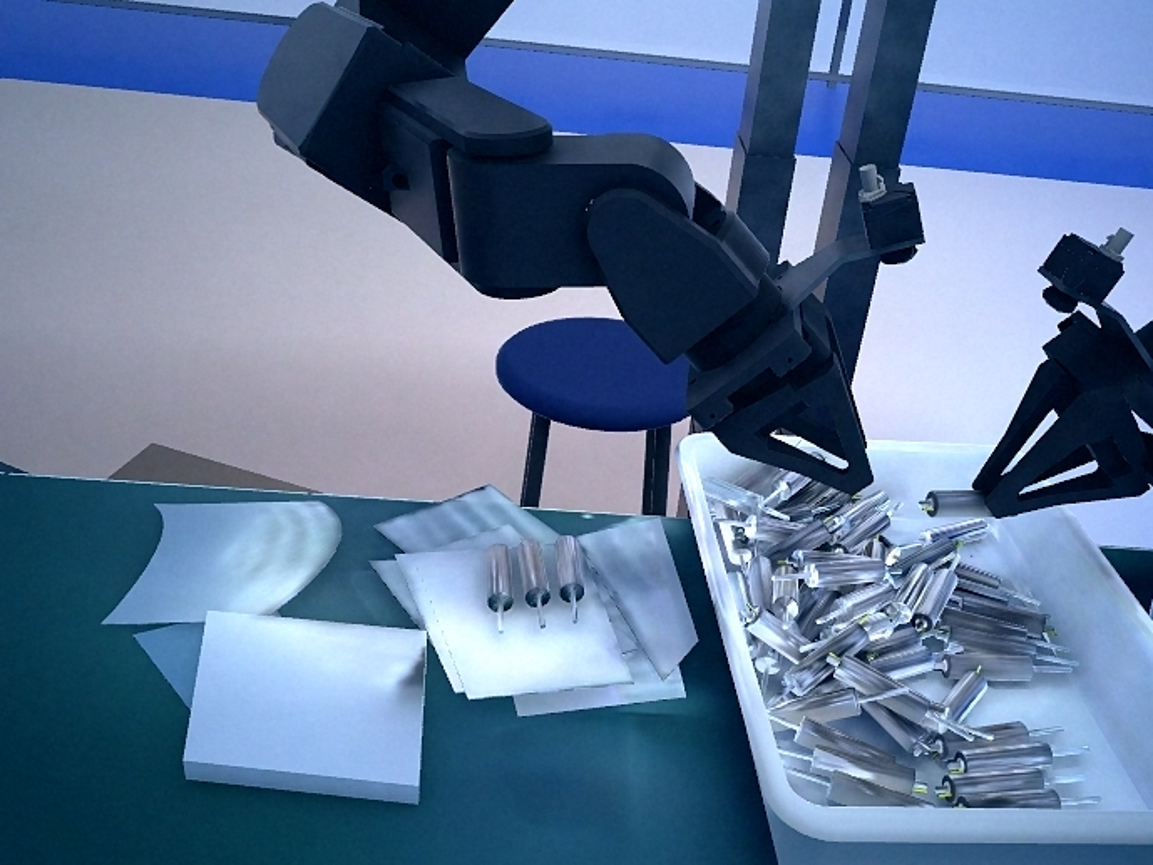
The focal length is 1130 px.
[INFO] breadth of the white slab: 134 mm
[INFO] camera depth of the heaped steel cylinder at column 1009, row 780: 569 mm
